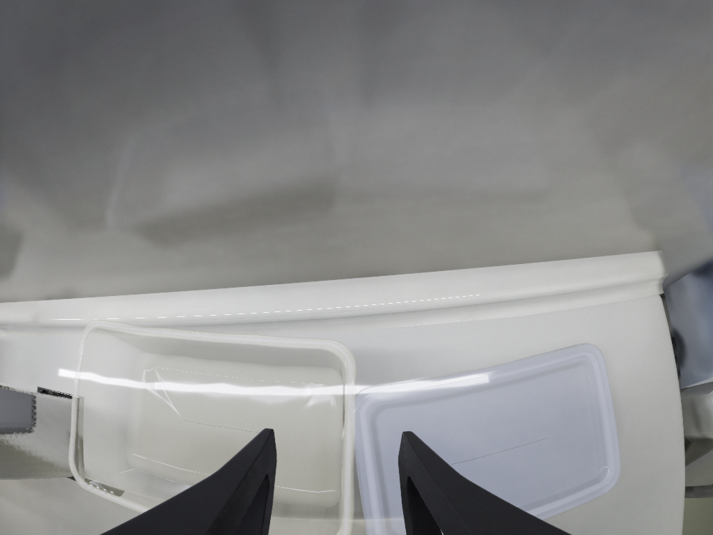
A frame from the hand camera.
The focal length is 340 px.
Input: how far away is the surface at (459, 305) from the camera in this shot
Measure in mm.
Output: 164 millimetres
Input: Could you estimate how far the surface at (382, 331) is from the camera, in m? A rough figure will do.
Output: 0.17 metres
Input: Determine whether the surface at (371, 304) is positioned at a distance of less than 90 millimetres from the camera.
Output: no
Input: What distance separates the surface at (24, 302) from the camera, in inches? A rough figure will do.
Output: 7 inches
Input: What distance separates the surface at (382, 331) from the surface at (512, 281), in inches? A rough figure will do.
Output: 3 inches
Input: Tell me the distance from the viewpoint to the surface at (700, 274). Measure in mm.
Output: 209 millimetres
